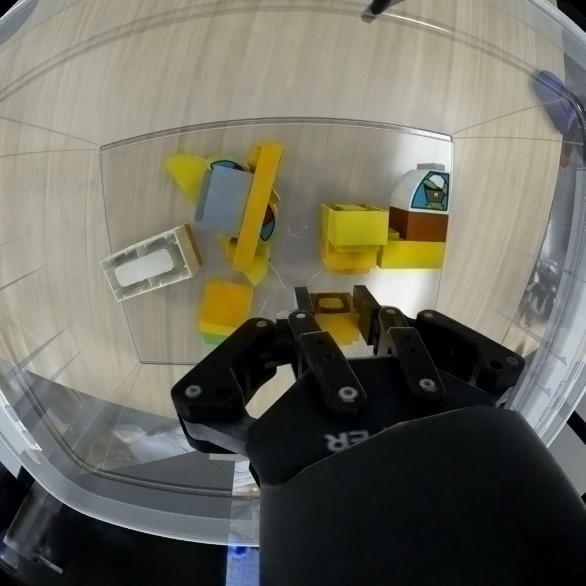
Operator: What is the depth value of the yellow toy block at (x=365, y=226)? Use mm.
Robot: It's about 145 millimetres away.
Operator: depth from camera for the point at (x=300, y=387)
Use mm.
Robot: The point at (x=300, y=387) sits about 85 millimetres away.
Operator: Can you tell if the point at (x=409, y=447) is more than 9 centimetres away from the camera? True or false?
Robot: false
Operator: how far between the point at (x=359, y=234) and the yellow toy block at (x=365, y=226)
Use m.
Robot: It's about 0.005 metres.
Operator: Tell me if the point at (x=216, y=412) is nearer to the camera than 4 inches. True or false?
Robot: true
